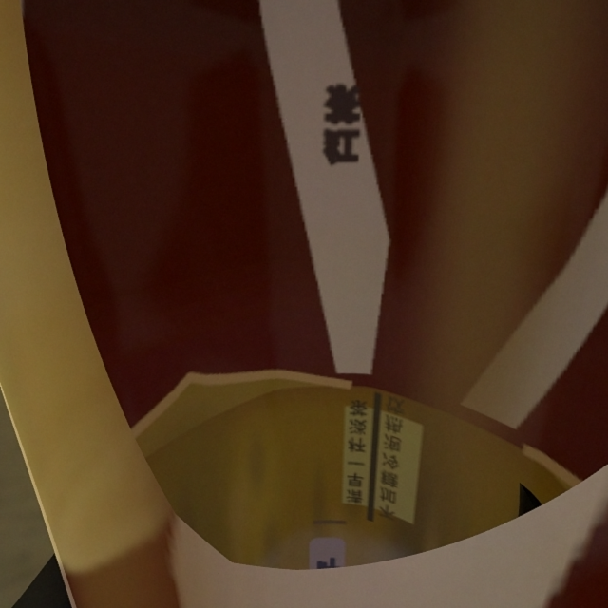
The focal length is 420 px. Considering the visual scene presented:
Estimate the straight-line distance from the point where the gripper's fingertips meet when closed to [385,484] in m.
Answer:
0.018

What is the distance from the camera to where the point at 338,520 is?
0.332ft

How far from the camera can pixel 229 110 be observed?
67mm

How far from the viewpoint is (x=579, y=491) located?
0.014 m

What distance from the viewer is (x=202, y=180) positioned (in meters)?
0.066

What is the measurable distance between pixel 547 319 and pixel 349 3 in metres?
0.057

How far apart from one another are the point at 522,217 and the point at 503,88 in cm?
1.8

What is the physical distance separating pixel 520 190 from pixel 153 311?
0.057 metres

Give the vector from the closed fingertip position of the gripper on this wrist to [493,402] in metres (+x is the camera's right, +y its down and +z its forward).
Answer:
(0.027, -0.024, -0.010)

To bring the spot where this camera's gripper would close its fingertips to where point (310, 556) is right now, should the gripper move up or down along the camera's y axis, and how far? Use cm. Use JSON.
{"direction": "down", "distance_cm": 2.1}

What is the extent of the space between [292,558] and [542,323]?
0.082 m

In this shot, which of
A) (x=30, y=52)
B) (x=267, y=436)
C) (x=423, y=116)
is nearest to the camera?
(x=30, y=52)

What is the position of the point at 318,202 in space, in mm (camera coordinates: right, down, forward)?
(3, -18, 77)

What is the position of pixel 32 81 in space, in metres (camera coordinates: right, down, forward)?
(-0.029, -0.024, 0.046)

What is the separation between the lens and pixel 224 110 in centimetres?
6.6

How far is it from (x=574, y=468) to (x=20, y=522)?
17.3cm

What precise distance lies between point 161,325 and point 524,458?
6.3 cm

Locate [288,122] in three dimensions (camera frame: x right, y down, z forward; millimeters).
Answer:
(-3, -31, 73)

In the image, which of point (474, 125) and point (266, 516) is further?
point (266, 516)

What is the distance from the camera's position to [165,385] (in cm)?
7.0

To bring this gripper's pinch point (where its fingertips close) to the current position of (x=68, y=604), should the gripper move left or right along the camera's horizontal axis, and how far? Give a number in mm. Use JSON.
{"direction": "left", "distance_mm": 35}

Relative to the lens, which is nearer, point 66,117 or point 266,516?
point 66,117

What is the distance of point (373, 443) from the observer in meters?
0.093

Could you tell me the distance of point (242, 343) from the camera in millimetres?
80

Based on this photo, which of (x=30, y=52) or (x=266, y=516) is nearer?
(x=30, y=52)

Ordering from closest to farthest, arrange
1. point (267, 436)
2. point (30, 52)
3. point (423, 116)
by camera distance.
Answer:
point (30, 52)
point (423, 116)
point (267, 436)

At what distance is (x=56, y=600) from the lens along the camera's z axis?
0.176 feet
